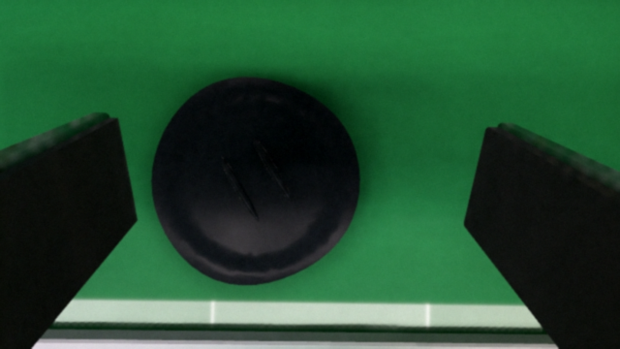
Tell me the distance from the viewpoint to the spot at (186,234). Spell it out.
Fourteen centimetres
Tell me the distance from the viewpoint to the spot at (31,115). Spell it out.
Fifteen centimetres
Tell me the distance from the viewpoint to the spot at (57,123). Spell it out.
Fifteen centimetres
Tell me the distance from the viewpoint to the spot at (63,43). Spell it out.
Fifteen centimetres
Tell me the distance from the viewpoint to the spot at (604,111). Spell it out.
Fifteen centimetres
